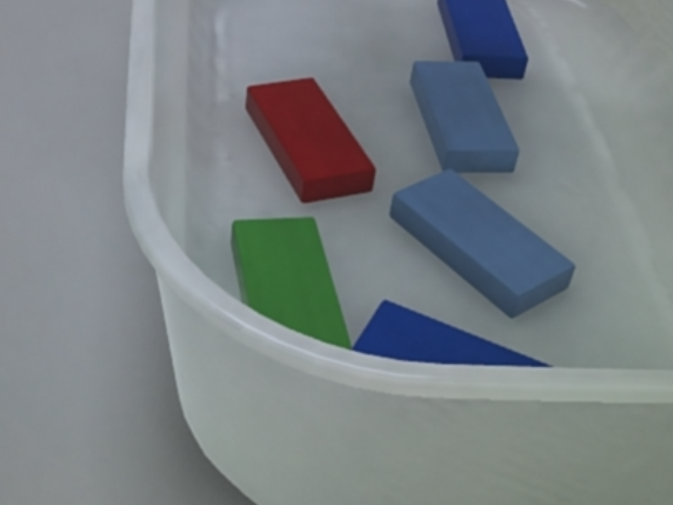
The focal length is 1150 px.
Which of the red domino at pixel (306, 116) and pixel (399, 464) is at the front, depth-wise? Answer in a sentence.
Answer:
It looks like pixel (399, 464) is nearer.
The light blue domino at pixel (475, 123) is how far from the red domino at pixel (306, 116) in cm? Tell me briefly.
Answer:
Looks like 4.5 cm.
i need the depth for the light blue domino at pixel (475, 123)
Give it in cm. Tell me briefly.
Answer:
Around 30.4 cm.
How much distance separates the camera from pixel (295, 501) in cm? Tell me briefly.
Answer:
Close to 20.0 cm.
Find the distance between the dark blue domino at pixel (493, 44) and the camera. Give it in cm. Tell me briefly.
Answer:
Somewhere near 33.6 cm.
